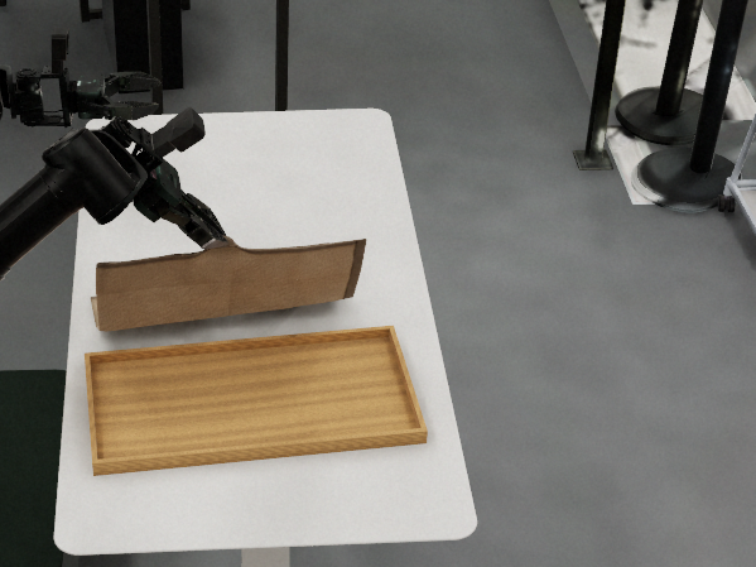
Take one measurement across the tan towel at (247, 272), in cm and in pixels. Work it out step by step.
Actual span ≈ 42.0 cm
Endpoints: (96, 292), (363, 258)
Span in the image = √((363 - 96)² + (292 - 258)²) = 269 px
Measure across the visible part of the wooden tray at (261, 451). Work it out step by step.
Actual span ≈ 50.1 cm
Endpoints: (92, 468), (427, 435)
Span in the image = √((427 - 92)² + (468 - 435)²) = 337 px
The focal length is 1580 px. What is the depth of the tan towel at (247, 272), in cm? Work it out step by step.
Distance = focal length · actual span / span in the image = 1580 · 42.0 / 269 = 246.7 cm
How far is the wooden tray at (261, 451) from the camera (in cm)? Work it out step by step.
Distance = focal length · actual span / span in the image = 1580 · 50.1 / 337 = 234.9 cm
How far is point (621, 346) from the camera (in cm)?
385.2
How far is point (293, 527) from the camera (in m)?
2.24
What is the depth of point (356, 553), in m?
3.30
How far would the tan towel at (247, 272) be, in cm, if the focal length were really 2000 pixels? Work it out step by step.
Distance = focal length · actual span / span in the image = 2000 · 42.0 / 269 = 312.3 cm
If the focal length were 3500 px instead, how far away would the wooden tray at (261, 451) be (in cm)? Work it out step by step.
Distance = focal length · actual span / span in the image = 3500 · 50.1 / 337 = 520.3 cm
